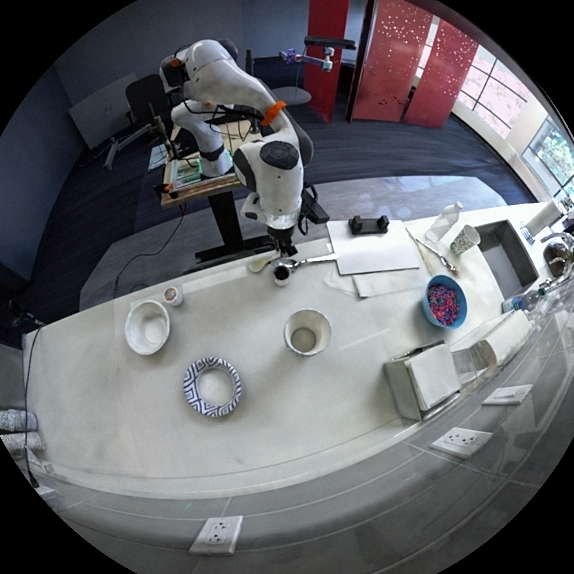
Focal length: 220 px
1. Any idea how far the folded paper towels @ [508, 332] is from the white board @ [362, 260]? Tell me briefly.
Around 50.7 cm.
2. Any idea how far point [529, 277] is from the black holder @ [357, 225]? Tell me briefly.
Around 126.2 cm.
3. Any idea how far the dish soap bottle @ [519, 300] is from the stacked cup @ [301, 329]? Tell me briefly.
Around 85.0 cm.
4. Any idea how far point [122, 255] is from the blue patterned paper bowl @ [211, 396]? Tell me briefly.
Around 184.5 cm.
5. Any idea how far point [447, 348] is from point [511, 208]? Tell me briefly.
Around 138.1 cm.
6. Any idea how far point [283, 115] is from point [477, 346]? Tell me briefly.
Around 74.7 cm.
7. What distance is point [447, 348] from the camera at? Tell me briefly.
The depth is 43.4 cm.
